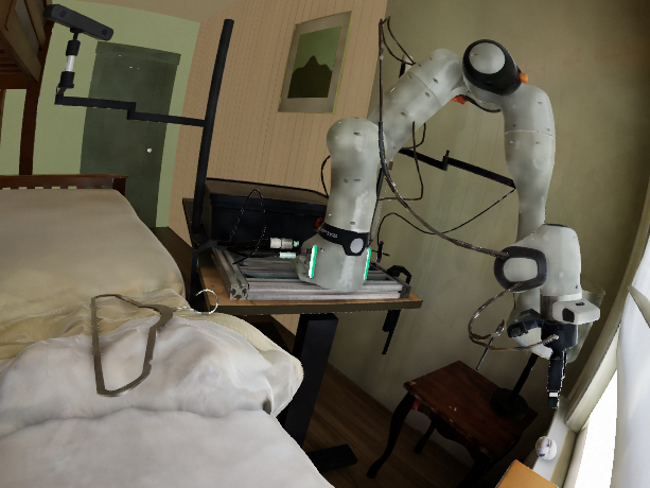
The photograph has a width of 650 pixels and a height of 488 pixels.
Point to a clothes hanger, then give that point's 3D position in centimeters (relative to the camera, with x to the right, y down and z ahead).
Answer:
[97,355], at (-28.8, 14.0, 34.4)

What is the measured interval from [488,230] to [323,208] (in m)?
0.688

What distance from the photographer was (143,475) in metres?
0.272

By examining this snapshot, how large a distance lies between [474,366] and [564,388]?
0.415 meters

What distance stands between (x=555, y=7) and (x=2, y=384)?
1.890m

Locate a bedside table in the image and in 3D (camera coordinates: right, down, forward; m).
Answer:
(440, 397), at (0.390, 0.498, 0.996)

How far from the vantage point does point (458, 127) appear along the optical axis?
4.375ft

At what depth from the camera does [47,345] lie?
31.6 cm

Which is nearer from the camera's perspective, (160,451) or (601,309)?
(160,451)

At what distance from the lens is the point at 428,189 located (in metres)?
1.460

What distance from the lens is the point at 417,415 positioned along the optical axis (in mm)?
1491

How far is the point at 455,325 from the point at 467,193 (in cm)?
56.1

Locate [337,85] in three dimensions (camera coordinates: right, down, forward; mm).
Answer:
(85, -911, 1805)

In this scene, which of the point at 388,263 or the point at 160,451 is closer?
the point at 160,451

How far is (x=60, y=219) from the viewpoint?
37.01 inches

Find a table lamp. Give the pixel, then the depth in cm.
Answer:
(504, 404), 94.0 cm

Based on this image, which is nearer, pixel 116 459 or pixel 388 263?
pixel 116 459

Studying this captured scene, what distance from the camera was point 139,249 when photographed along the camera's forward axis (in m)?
0.848

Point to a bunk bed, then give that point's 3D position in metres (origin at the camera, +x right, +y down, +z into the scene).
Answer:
[6,29], at (-0.761, -0.556, 0.443)

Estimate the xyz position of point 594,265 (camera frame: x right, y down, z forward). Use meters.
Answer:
(0.971, 0.061, 0.950)

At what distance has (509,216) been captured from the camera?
1197mm
